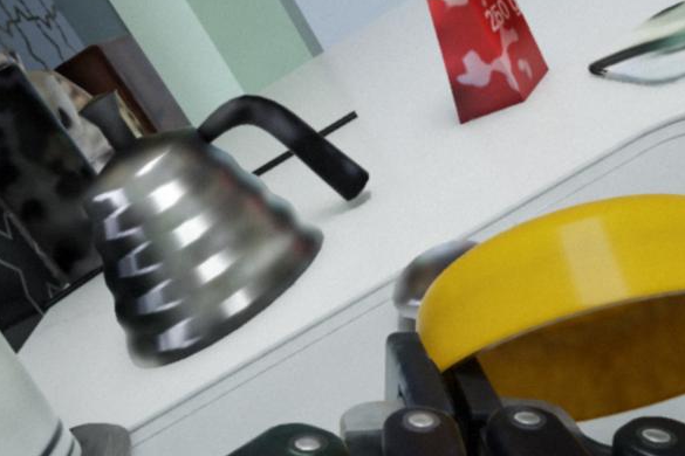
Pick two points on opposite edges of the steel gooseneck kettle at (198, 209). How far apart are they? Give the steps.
Physical span ≈ 18.3 cm
Edges: (93, 241), (358, 163)
Apparent span = √((358 - 93)² + (241 - 163)²) = 276 px
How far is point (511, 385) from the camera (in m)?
0.195
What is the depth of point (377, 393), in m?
0.316
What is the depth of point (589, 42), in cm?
59.1
